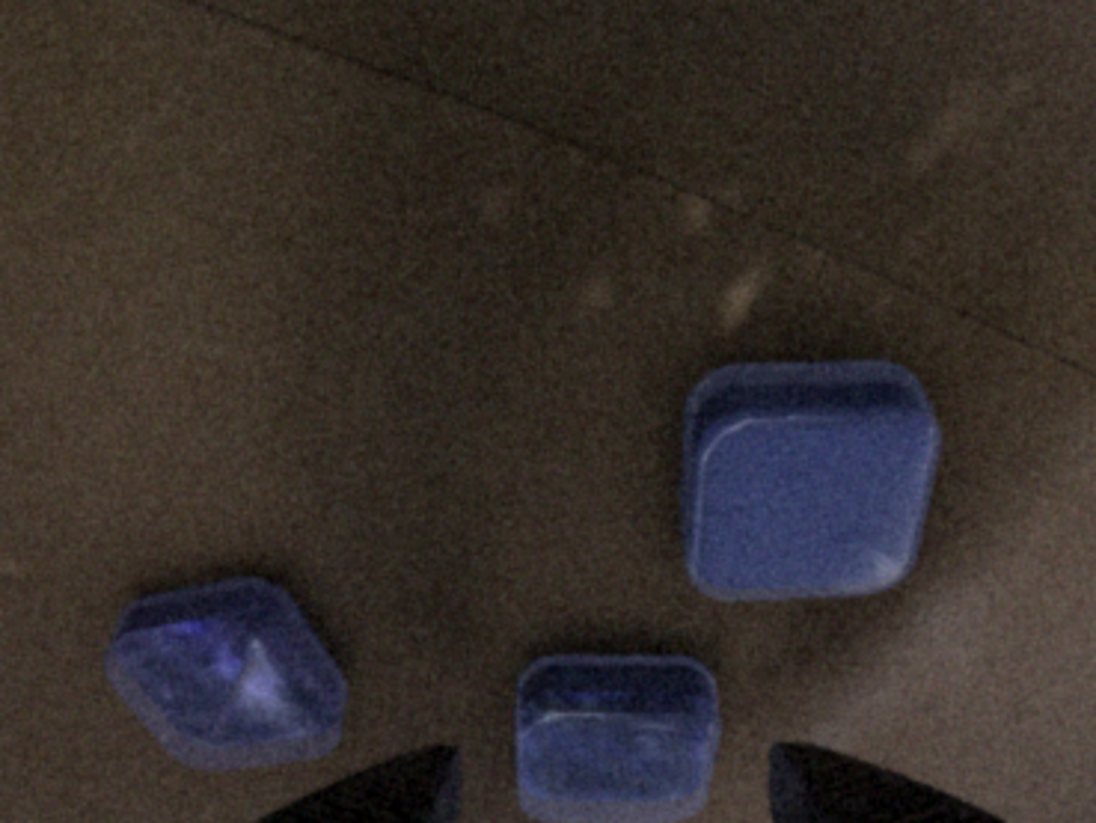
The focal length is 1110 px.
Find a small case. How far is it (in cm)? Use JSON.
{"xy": [809, 485], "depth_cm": 15.1}
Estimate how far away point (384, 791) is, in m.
0.156
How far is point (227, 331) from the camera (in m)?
0.155
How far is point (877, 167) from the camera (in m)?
0.140
